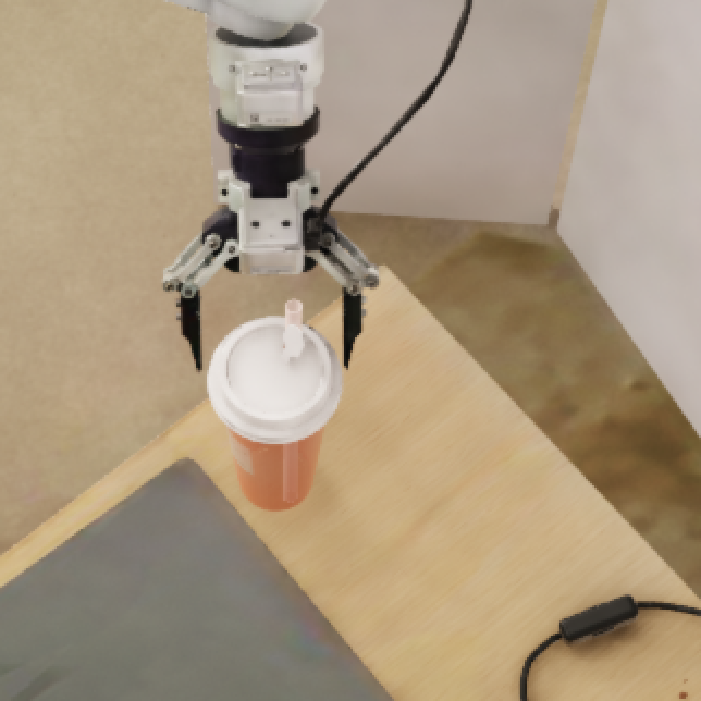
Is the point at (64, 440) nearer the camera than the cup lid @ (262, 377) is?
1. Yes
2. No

2.

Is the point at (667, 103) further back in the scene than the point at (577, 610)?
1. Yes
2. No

1.

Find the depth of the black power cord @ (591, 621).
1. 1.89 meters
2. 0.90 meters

1.

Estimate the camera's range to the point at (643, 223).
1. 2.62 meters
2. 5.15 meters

1.

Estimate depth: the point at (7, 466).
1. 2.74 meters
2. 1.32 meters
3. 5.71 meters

1.

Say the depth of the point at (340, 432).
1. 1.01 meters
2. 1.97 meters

2.

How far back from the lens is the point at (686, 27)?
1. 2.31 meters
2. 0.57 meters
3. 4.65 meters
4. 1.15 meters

1.

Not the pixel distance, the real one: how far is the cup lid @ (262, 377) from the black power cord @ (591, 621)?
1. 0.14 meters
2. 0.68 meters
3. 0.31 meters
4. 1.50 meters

3.

